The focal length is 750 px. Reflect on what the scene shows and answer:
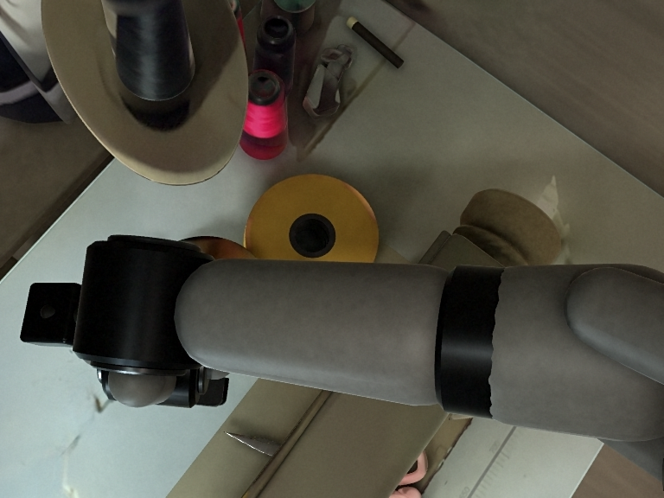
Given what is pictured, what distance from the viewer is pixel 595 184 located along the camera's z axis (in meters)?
0.771

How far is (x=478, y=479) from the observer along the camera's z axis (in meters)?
0.684

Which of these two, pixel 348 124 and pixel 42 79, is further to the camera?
pixel 42 79

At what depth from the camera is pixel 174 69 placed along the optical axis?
462mm

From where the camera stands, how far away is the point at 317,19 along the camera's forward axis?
0.791m

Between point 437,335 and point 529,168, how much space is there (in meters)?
0.512

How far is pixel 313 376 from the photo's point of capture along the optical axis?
322 mm

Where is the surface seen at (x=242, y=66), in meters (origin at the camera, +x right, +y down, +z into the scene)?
(-0.061, -0.124, 0.507)

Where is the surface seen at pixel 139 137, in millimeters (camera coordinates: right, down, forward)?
(-125, -73, 487)

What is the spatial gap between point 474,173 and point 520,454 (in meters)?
0.277

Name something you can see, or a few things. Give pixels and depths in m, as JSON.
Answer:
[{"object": "large black thread cone", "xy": [138, 35], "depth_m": 0.419}, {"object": "slim black rod", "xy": [399, 62], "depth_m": 0.775}]

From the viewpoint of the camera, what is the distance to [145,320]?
339 millimetres

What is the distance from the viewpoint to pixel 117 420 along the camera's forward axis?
66.9 centimetres

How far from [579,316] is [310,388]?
446mm

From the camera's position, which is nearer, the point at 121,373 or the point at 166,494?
the point at 121,373

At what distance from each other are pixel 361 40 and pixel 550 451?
0.453m

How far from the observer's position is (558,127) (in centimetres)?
78.4

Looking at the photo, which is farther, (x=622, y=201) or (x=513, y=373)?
(x=622, y=201)
